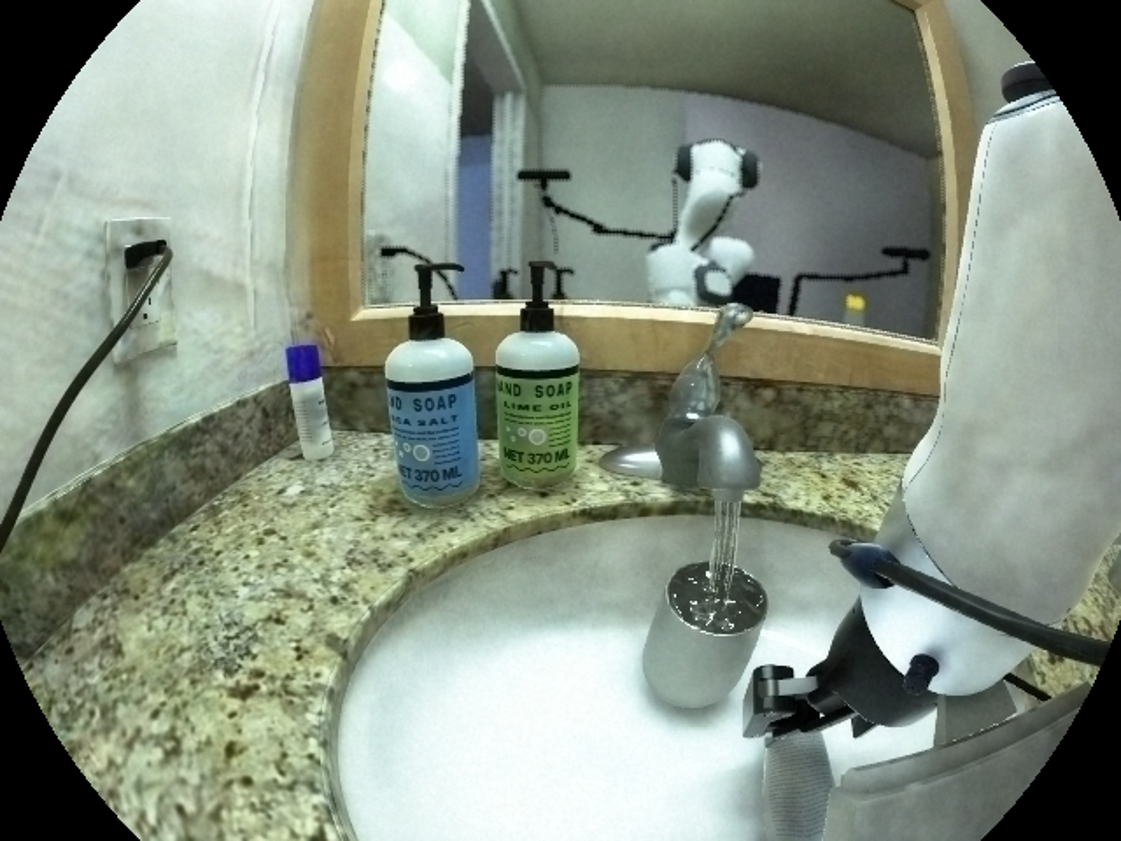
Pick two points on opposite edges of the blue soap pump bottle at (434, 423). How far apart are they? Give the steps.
Physical size ≈ 6.4 cm
Edge pixels: (390, 426), (476, 421)
Size in the image = √((476 - 390)² + (426 - 421)²) = 86 px
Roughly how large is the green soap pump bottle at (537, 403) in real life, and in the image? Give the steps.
Physical size ≈ 12.4 cm
Edge pixels: (537, 332), (537, 488)
Size in the image = 488 - 332 = 156 px
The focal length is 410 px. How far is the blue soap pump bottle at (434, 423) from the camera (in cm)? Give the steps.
Depth = focal length · physical size / size in the image = 410 · 6.4 / 86 = 30.5 cm
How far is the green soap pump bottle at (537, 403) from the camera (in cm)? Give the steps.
Depth = focal length · physical size / size in the image = 410 · 12.4 / 156 = 32.6 cm
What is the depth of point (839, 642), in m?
0.137
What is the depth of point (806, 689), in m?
0.147
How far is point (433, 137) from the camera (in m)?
0.347
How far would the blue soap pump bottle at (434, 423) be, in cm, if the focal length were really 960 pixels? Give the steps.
Depth = focal length · physical size / size in the image = 960 · 6.4 / 86 = 71.4 cm
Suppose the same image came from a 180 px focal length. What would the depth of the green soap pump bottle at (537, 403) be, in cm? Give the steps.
Depth = focal length · physical size / size in the image = 180 · 12.4 / 156 = 14.3 cm
